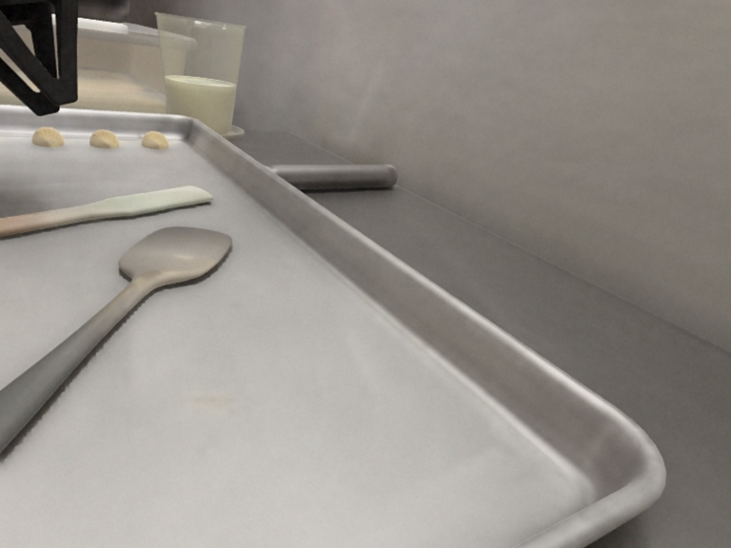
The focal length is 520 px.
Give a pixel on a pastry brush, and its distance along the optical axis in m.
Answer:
[19, 225], 0.325 m

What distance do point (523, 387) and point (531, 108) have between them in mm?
321

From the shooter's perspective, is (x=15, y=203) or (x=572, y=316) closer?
(x=572, y=316)

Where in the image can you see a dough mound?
[104, 140]

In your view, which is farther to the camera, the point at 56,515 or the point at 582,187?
the point at 582,187

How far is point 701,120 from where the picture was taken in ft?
1.14

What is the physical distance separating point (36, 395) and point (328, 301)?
15.5 centimetres

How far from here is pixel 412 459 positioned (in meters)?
0.20

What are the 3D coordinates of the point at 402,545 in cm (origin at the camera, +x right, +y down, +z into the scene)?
(1.1, 8.4, 16.1)

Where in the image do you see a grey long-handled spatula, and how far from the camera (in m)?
[186,254], 0.318 m

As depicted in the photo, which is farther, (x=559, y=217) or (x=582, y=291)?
(x=559, y=217)

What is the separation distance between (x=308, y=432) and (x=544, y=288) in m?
0.24

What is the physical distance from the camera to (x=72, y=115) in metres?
0.59

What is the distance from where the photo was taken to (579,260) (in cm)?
43.7

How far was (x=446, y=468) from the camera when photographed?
193 mm

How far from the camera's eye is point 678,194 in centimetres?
36.3

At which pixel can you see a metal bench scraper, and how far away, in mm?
[379,175], 558 mm

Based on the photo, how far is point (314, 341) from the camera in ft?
0.86

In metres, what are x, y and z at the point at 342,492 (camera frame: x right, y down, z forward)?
(-0.008, 0.075, 0.176)

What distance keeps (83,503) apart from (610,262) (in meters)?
0.39

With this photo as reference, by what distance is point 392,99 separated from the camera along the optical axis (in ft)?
2.11
